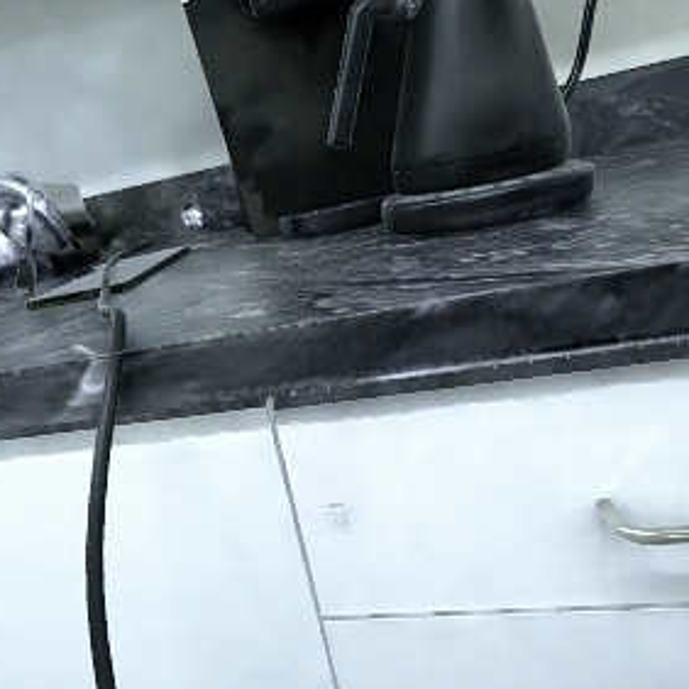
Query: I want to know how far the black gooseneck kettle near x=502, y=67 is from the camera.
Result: That's 0.398 metres.
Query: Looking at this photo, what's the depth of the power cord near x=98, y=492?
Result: Depth: 0.217 metres.
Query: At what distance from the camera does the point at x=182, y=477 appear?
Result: Maybe 0.291 metres.
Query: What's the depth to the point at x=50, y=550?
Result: Around 0.314 metres.
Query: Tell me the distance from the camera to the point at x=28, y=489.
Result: 0.296 metres or so.
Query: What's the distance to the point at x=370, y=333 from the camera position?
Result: 0.247 metres.
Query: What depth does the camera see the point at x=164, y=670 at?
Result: I'd say 0.352 metres.
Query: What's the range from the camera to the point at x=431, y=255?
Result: Estimated at 0.340 metres.
